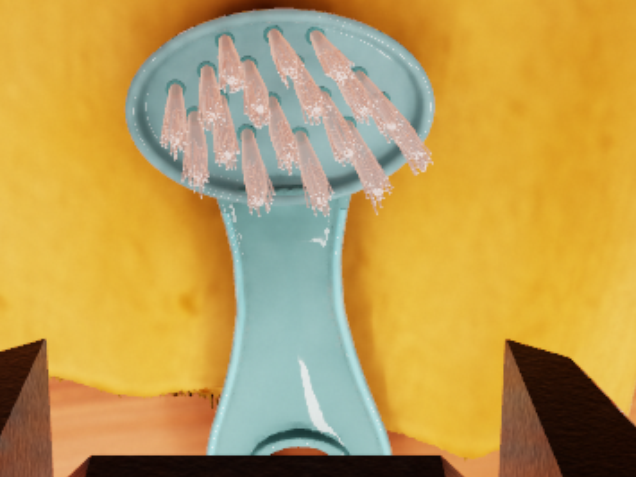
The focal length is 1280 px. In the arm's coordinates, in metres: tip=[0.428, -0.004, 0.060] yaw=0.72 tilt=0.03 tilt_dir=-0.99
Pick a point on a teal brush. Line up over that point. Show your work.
Teal brush: pixel (217, 106)
Spot straight below the gripper: (279, 301)
Gap right in the picture ≈ -0.008 m
Gap up in the picture ≈ 0.040 m
Picture right, in the arm's axes = (cos(yaw), sin(yaw)) = (cos(0.72), sin(0.72)) = (0.752, 0.659)
Picture up, in the arm's axes = (-sin(yaw), cos(yaw)) = (-0.659, 0.752)
Move = gap right · picture right + gap up · picture up = -0.008 · (0.752, 0.659) + 0.040 · (-0.659, 0.752) = (-0.032, 0.025) m
Target = tip + move = (0.428, -0.004) + (-0.032, 0.025) = (0.396, 0.021) m
Length of the move = √((-0.032)² + 0.025²) = 0.041 m
Lined up before the move (within 0.02 m)? 0.041 ≥ 0.02, so no
